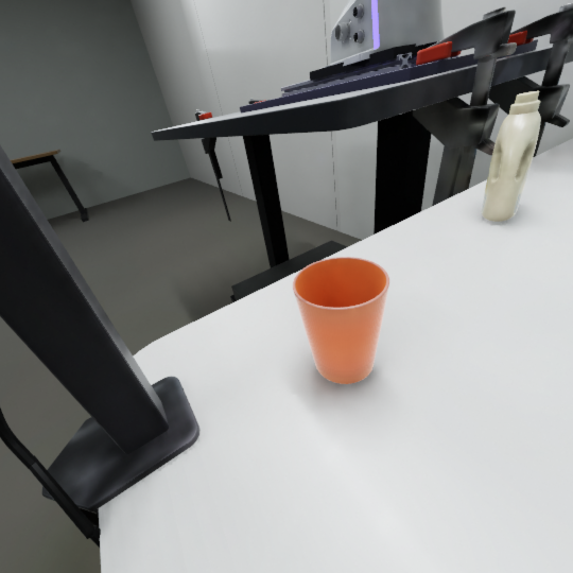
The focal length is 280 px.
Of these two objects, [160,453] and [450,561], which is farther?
[160,453]

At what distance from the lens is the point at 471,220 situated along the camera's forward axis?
0.881 ft

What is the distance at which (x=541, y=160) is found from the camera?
14.82 inches

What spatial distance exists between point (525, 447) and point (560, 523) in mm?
24

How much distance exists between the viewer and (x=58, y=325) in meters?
0.09

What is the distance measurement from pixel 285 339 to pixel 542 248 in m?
0.20

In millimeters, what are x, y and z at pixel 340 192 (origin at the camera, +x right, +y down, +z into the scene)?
(319, -555, 1716)

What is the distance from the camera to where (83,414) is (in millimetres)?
942

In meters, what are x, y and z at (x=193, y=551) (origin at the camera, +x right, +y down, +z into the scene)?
(-0.033, 0.093, 0.092)

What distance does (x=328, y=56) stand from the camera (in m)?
1.40

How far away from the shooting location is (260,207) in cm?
111.3

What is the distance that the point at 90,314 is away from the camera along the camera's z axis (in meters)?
0.09

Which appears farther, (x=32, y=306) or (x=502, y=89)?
(x=502, y=89)

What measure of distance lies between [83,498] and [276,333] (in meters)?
0.12

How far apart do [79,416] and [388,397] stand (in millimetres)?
1191

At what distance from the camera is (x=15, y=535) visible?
66.0cm

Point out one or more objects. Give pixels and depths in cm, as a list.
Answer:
- orange cup (325, 294): 14.8 cm
- cream toy (513, 176): 23.3 cm

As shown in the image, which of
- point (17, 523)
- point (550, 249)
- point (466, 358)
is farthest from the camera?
point (17, 523)
